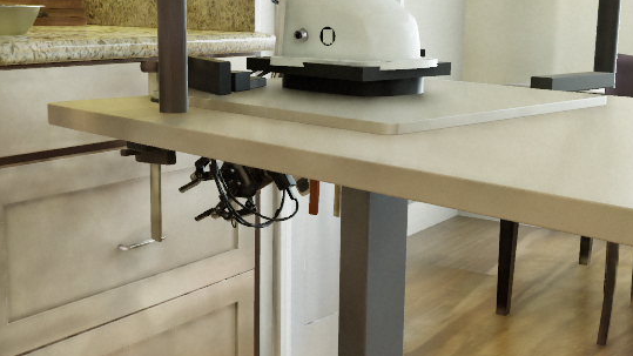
### What distance separates the table near (512, 227) from the camera, in m?
2.90m

### What distance is the point at (248, 313) from the camera at, in m?
1.96m

### Please verify whether the lens is less than 3m from the point at (60, 286).
yes

### What is the direct line distance between the table near (512, 227) and the point at (479, 105), in m?
1.90m

### In terms of depth, which comes first from the camera: the point at (448, 140) or the point at (479, 105)?
the point at (448, 140)

